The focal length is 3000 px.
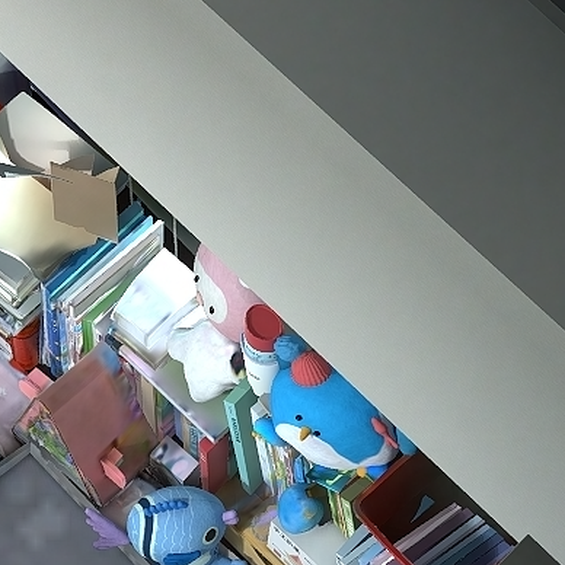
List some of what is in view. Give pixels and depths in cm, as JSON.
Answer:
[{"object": "upright book", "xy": [114, 274], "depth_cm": 429.9}, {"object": "blue plush toy", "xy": [198, 523], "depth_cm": 424.9}]

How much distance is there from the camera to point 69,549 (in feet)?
14.447

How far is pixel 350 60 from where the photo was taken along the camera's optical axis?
118.20 inches

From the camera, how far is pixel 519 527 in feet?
8.994

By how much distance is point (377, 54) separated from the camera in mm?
3006

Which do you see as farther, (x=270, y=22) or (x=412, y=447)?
(x=412, y=447)

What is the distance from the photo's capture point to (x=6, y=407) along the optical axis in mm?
4513

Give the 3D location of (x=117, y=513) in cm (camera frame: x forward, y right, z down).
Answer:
(443.6, -24.5, 34.2)

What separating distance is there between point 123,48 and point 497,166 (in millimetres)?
432

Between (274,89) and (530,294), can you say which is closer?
(274,89)

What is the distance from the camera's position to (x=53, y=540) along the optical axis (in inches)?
173.60

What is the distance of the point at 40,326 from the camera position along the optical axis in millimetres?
4428

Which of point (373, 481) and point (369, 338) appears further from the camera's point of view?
point (373, 481)

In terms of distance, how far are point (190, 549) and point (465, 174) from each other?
1.438m

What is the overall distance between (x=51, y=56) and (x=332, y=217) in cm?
43.0

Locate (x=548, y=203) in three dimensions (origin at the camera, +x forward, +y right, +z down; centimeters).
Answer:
(293.0, 26.0, -7.8)

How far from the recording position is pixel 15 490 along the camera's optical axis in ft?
14.588

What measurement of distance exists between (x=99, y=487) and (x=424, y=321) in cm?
187.8
